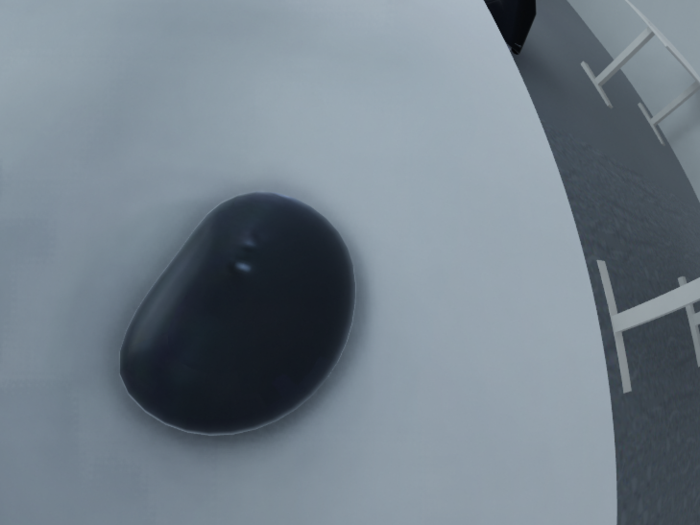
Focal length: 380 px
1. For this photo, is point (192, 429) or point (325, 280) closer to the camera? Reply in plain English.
Point (192, 429), I think.
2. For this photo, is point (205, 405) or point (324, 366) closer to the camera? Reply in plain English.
Point (205, 405), I think.
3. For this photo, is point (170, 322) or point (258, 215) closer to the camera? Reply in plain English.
Point (170, 322), I think.
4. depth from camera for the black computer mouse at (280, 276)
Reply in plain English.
Maybe 11.9 cm.
